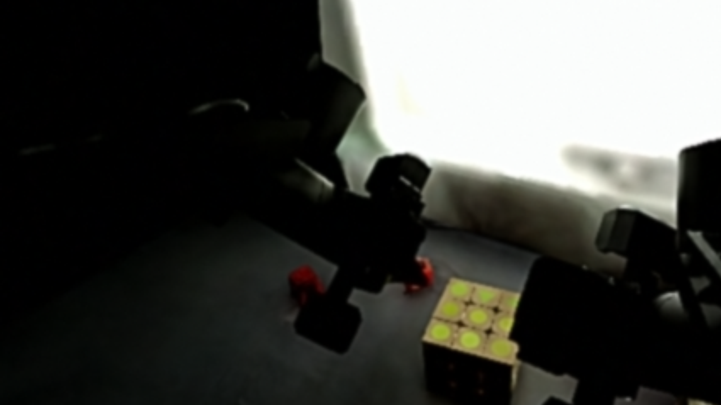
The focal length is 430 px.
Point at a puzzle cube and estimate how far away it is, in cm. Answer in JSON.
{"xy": [480, 356], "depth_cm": 39.7}
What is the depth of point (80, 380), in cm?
50.1
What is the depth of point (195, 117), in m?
0.242
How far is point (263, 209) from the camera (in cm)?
31.6
